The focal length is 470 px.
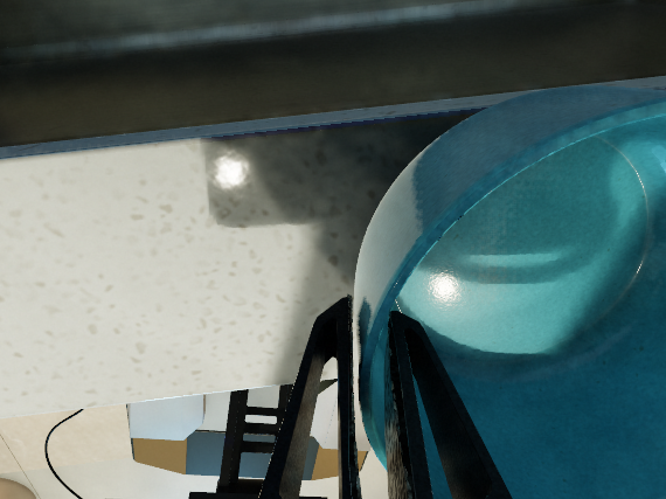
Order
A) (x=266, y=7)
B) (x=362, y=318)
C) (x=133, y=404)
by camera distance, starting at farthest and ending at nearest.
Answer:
(x=133, y=404) → (x=266, y=7) → (x=362, y=318)

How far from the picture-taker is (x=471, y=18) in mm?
314

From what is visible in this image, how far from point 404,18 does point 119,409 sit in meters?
1.305

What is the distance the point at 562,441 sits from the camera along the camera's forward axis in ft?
0.468

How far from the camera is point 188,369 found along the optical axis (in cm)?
17.7

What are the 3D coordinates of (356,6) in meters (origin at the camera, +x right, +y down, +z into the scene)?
(0.016, -0.163, 0.315)

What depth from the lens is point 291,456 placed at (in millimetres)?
75

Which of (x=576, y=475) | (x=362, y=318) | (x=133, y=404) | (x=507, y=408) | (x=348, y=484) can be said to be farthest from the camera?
(x=133, y=404)

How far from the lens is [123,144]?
138 millimetres

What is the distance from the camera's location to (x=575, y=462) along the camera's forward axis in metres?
0.136

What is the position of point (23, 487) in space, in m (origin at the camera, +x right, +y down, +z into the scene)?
(-0.929, 0.717, 1.388)

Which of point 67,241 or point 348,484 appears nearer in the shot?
point 348,484

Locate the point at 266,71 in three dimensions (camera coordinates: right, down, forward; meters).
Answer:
(-0.031, -0.082, 0.218)

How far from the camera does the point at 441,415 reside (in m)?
0.088

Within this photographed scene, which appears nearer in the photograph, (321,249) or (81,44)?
(321,249)

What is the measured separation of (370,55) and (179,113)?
108mm

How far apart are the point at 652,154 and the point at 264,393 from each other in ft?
3.168

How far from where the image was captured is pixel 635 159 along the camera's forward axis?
0.430 feet

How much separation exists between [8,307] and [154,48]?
21.7cm

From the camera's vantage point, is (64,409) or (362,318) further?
(64,409)

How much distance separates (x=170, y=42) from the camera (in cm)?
31.4

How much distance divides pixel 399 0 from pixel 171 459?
1.077 meters

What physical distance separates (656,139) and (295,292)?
0.379 feet
